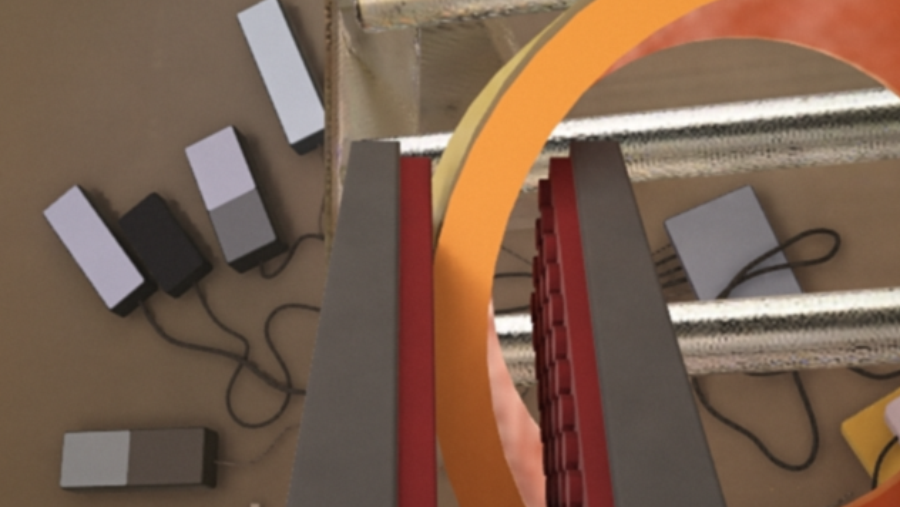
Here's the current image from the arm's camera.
Input: Width across the rectangular electronic block at <231, 165>, please. (Unit: metres)
Output: 0.06 m.
Input: Okay, and how long is the rectangular electronic block at <231, 165>?
(A) 0.22 m
(B) 0.12 m
(C) 0.07 m
(D) 0.39 m
Output: (B)
Input: Depth of the long white-topped block at <271, 30> from the viewer?
(A) 2.73 m
(B) 1.35 m
Output: (B)
